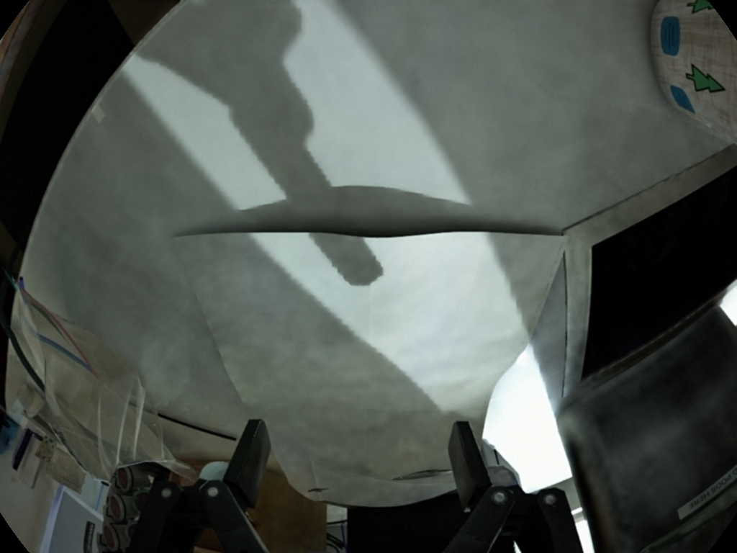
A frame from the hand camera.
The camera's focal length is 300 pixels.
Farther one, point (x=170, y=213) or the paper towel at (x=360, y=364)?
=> In this photo, of point (x=170, y=213) and the paper towel at (x=360, y=364), the more distant one is the paper towel at (x=360, y=364).
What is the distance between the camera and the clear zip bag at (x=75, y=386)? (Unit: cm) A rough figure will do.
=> By my estimate, the clear zip bag at (x=75, y=386) is 10 cm from the camera.
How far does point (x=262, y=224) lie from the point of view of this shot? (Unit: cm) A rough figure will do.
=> From the lens, point (x=262, y=224) is about 11 cm away.
